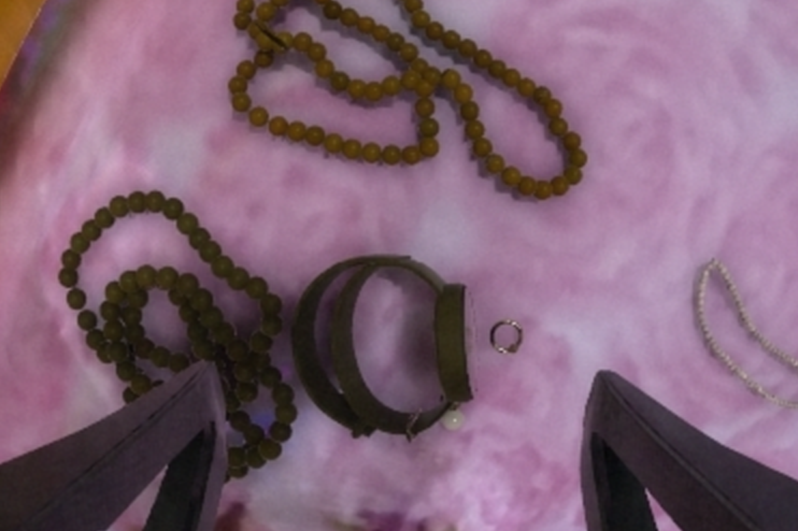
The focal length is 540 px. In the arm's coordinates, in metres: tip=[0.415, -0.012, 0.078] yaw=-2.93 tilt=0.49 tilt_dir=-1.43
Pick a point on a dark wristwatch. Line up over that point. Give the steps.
Dark wristwatch: pixel (461, 366)
Where the gripper would land: (394, 323)
Gap right in the picture ≈ 0.019 m
Gap up in the picture ≈ -0.007 m
Picture right, in the arm's axes = (cos(yaw), sin(yaw)) = (cos(-2.93), sin(-2.93)) = (-0.978, -0.210)
Picture up, in the arm's axes = (-sin(yaw), cos(yaw)) = (0.210, -0.978)
Move = gap right × picture right + gap up × picture up = 0.019 × (-0.978, -0.210) + (-0.007) × (0.210, -0.978) = (-0.020, 0.003) m
Target = tip + move = (0.415, -0.012) + (-0.020, 0.003) = (0.395, -0.009) m
Distance to move = √((-0.020)² + 0.003²) = 0.02022 m
Lined up before moving (within 0.02 m)? 0.02022 ≥ 0.02, so no
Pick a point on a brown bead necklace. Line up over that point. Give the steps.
Brown bead necklace: pixel (267, 41)
Where the gripper would land: (394, 323)
Gap right in the picture ≈ -0.047 m
Gap up in the picture ≈ 0.099 m
Picture right, in the arm's axes = (cos(yaw), sin(yaw)) = (cos(-2.93), sin(-2.93)) = (-0.978, -0.210)
Picture up, in the arm's axes = (-sin(yaw), cos(yaw)) = (0.210, -0.978)
Move = gap right × picture right + gap up × picture up = -0.047 × (-0.978, -0.210) + 0.099 × (0.210, -0.978) = (0.067, -0.087) m
Target = tip + move = (0.415, -0.012) + (0.067, -0.087) = (0.482, -0.099) m
Distance to move = √(0.067² + (-0.087)²) = 0.110 m
Lined up before moving (within 0.02 m)? 0.110 ≥ 0.02, so no
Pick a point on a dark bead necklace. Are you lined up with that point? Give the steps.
Dark bead necklace: pixel (194, 314)
Where the gripper would land: (394, 323)
Gap right in the picture ≈ -0.071 m
Gap up in the picture ≈ 0.001 m
Picture right, in the arm's axes = (cos(yaw), sin(yaw)) = (cos(-2.93), sin(-2.93)) = (-0.978, -0.210)
Picture up, in the arm's axes = (-sin(yaw), cos(yaw)) = (0.210, -0.978)
Move = gap right × picture right + gap up × picture up = -0.071 × (-0.978, -0.210) + 0.001 × (0.210, -0.978) = (0.070, 0.014) m
Target = tip + move = (0.415, -0.012) + (0.070, 0.014) = (0.485, 0.002) m
Distance to move = √(0.070² + 0.014²) = 0.071 m
Lined up (within 0.02 m)? 0.071 ≥ 0.02, so no
